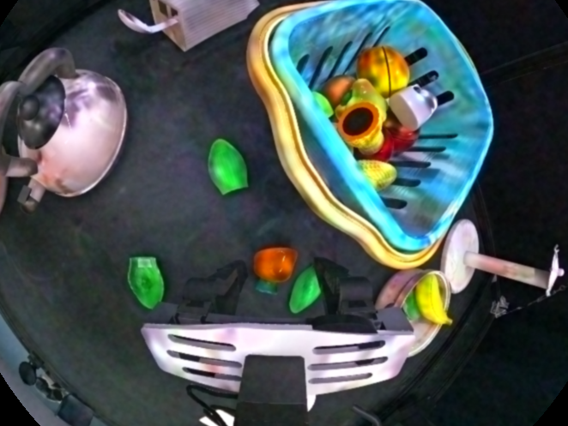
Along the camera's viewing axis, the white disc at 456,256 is 31.4cm out.
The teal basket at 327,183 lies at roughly 13.1cm from the camera.
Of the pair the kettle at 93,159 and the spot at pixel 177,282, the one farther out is the spot at pixel 177,282.
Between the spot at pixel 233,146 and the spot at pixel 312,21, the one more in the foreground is the spot at pixel 312,21.
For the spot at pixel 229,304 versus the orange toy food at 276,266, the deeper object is the orange toy food at 276,266.
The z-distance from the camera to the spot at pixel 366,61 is 19.0cm.
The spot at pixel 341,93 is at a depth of 20.6cm.
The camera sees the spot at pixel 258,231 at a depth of 23.0cm.
